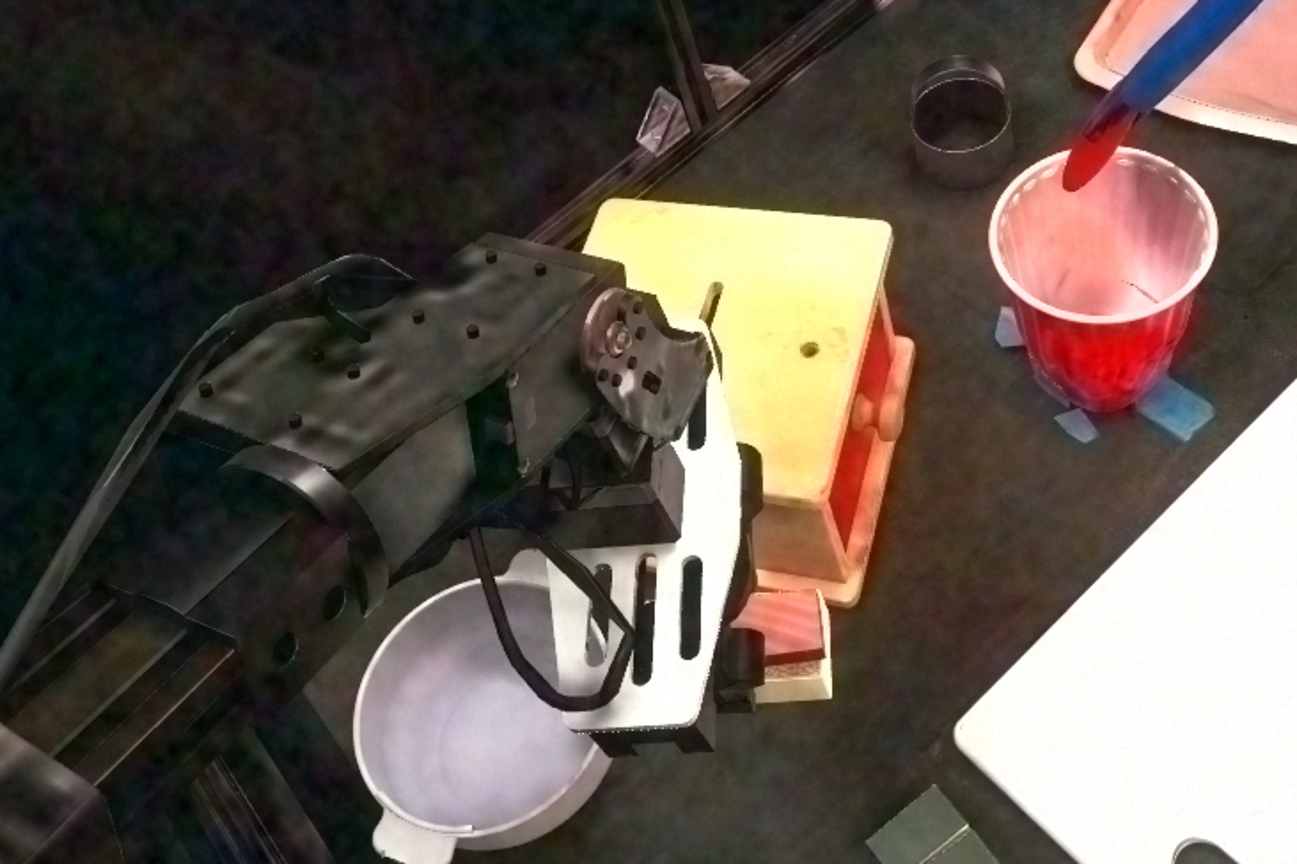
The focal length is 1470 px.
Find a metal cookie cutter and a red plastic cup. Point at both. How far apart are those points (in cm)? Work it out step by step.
Metal cookie cutter: at (987, 98), depth: about 84.3 cm
Red plastic cup: at (1106, 290), depth: about 75.1 cm
Difference across the image: about 11.3 cm
Depth difference = 84.3 - 75.1 = 9.2 cm
Distance = sqrt(difference across the image^2 + depth difference^2) = sqrt(11.3^2 + 9.2^2) = 14.6 cm
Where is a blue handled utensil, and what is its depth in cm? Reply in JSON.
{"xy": [1171, 70], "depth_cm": 56.8}
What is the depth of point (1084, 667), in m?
0.646
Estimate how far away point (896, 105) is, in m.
0.886
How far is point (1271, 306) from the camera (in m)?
0.739
